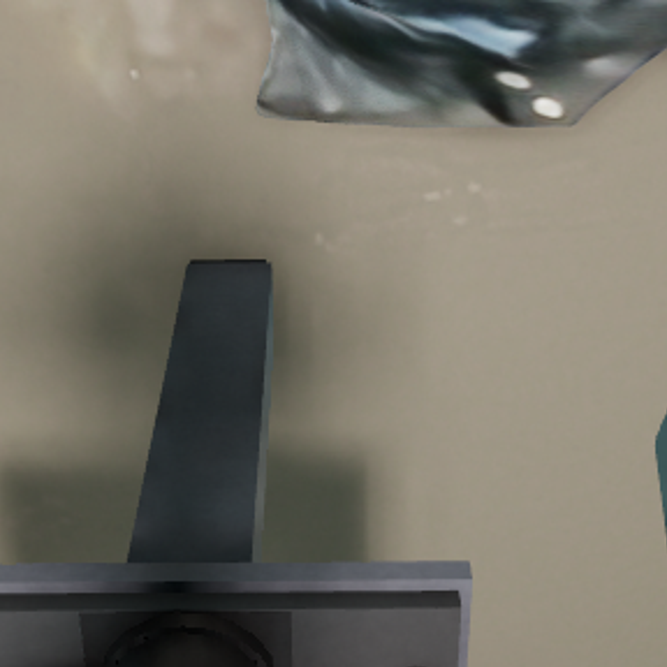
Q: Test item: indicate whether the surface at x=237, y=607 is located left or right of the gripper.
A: left
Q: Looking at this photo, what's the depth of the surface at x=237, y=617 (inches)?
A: The surface at x=237, y=617 sits about 20.0 inches away.
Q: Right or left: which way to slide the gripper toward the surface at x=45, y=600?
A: My answer: left.
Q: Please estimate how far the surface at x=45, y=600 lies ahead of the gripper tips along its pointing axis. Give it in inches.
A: The surface at x=45, y=600 is 5.5 inches ahead.
